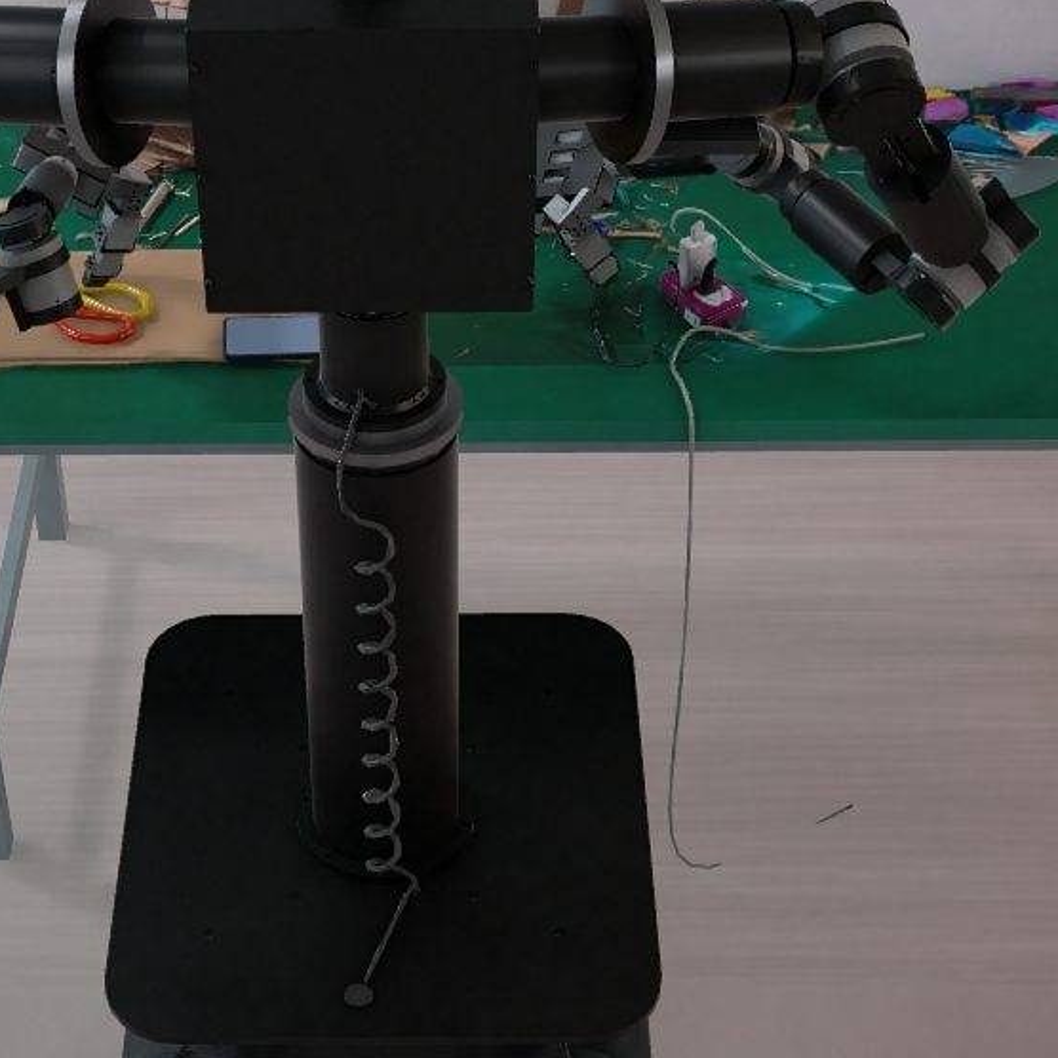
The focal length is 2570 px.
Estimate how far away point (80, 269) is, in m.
2.997
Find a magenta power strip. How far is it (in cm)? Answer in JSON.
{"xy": [733, 307], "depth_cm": 288.6}
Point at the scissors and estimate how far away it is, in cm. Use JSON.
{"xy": [97, 313], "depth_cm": 290.8}
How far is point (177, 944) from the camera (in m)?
2.634
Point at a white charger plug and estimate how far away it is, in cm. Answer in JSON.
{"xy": [695, 246], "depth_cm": 287.7}
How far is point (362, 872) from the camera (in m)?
2.693
